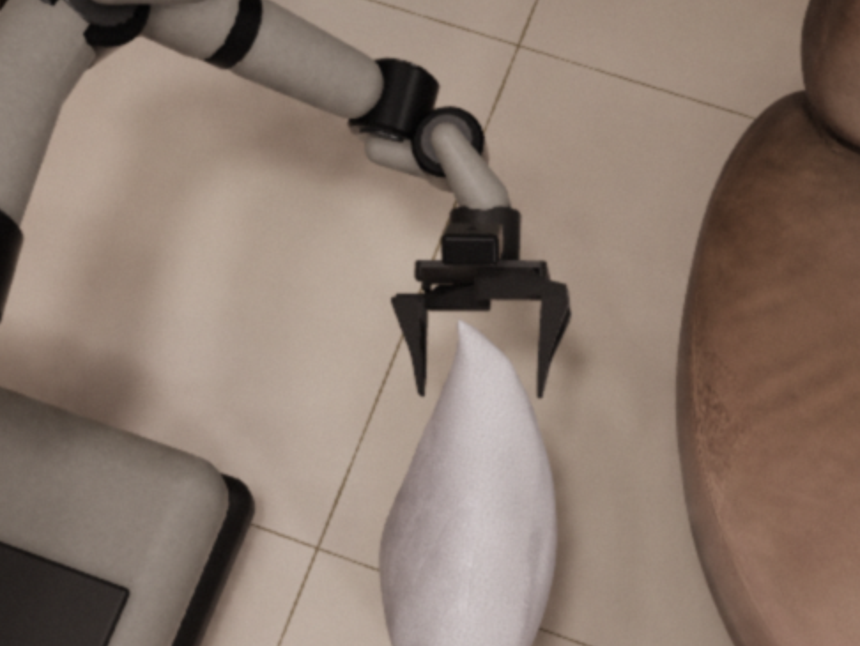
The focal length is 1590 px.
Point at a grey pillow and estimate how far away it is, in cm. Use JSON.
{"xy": [452, 531], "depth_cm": 116.3}
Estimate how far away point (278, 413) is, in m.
1.619
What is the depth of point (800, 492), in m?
1.152
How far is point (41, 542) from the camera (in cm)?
138.1
